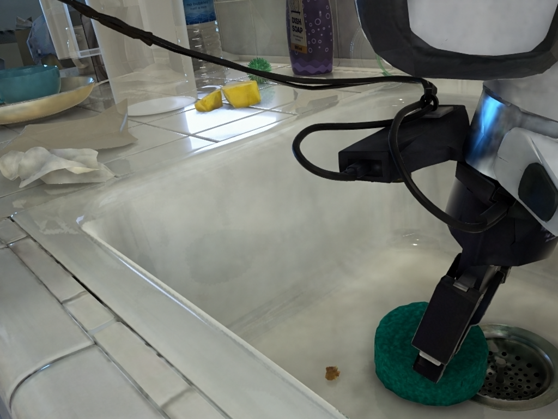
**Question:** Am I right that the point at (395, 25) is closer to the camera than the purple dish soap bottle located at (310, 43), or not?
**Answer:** yes

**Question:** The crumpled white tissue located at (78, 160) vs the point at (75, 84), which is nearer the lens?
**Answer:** crumpled white tissue located at (78, 160)

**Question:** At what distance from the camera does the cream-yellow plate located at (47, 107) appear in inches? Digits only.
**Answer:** 28.5

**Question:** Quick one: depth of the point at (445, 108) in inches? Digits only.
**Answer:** 15.4

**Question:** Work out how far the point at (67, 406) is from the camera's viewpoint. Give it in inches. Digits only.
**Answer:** 8.0

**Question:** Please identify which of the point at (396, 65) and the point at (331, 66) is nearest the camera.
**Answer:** point at (396, 65)

